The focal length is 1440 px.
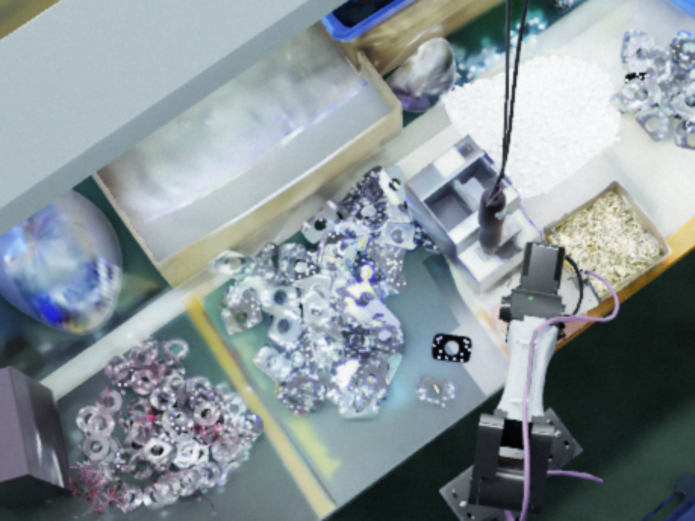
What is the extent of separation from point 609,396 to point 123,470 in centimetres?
112.8

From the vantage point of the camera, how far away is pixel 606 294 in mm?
2216

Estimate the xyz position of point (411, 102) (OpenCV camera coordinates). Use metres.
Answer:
(0.102, -0.254, 2.304)

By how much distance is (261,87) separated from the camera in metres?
2.286

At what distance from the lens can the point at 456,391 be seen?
220.2cm

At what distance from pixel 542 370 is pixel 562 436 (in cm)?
36.6

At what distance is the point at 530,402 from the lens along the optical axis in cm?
176.4

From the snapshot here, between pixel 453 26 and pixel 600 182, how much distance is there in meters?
0.351

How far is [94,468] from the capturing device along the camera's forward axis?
2216mm

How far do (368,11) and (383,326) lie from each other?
48.2 cm

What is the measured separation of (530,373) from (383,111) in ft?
2.057

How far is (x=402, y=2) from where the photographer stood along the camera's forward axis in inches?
82.62

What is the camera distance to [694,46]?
7.424 feet

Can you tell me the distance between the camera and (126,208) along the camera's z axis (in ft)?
7.486

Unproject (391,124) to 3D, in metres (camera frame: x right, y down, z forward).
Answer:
(0.069, -0.211, 2.238)

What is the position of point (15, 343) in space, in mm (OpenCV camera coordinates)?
(-518, 129, 2290)

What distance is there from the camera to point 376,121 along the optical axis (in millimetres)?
2187
